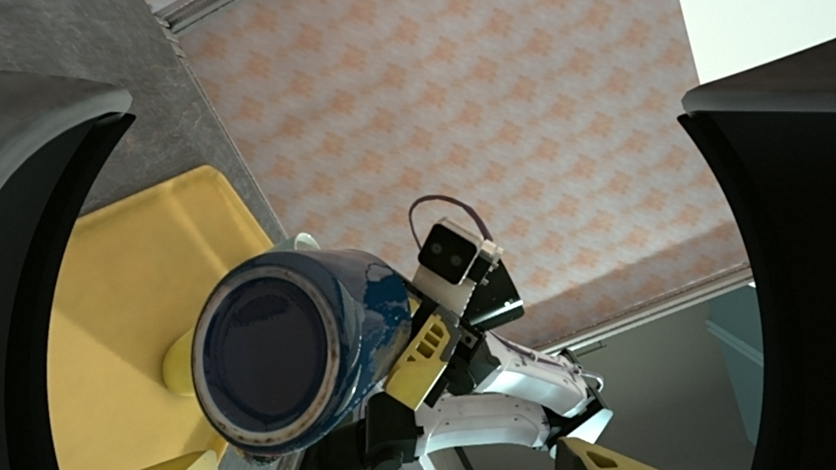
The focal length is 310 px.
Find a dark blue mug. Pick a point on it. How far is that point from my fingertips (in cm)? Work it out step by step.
Where the fingertips would meet: at (386, 454), depth ≈ 8.5 cm
Dark blue mug: at (319, 309), depth ≈ 12.6 cm
Ahead = object depth − fingertip depth = 12.6 − 8.5 = 4.1 cm
Right of the fingertips ≈ -3.1 cm
Down from the fingertips ≈ -2.6 cm
Distance = √(ahead² + right² + down²) = √(4.1² + (-3.1)² + (-2.6)²) = 5.8 cm
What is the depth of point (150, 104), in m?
0.447
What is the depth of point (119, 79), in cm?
41.4
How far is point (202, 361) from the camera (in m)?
0.134
